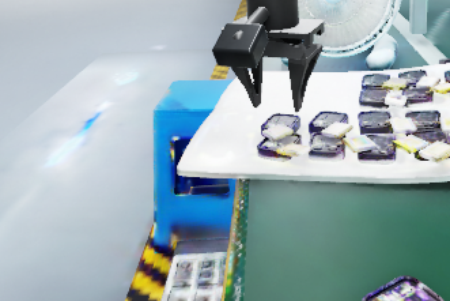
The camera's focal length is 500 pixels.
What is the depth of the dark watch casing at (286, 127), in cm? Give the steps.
Actual span ≈ 4.8 cm
Edges: (261, 127), (300, 127)
Apparent span = 300 − 261 = 39 px
Distance from the camera = focal length × actual span ÷ apparent span = 500 × 4.8 ÷ 39 = 61.5 cm
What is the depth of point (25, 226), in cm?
174.4
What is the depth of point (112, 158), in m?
2.191
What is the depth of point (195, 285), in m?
1.338
